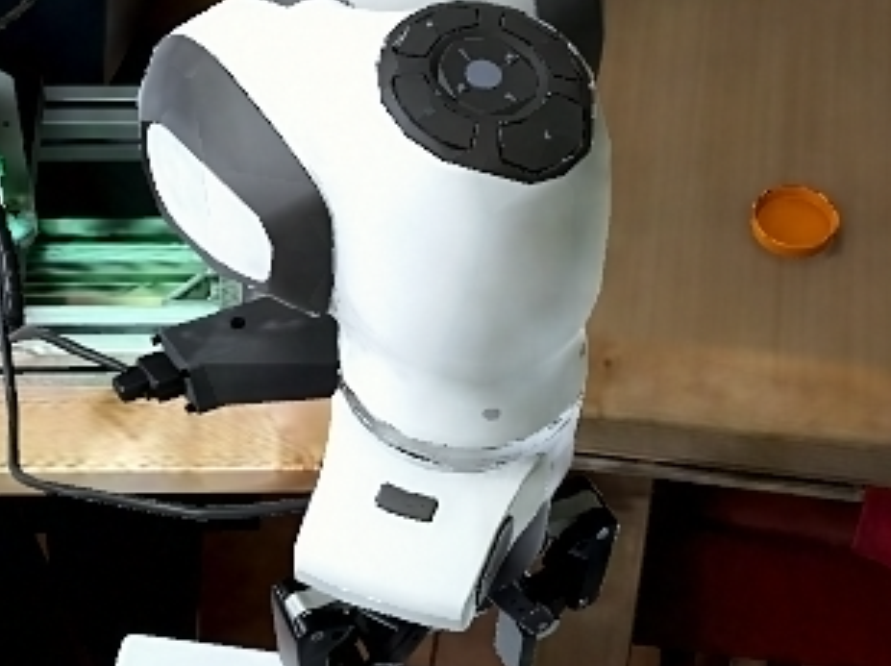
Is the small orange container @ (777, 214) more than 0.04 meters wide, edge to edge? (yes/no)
yes
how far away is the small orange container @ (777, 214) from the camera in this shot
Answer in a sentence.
It's 1.47 meters away.
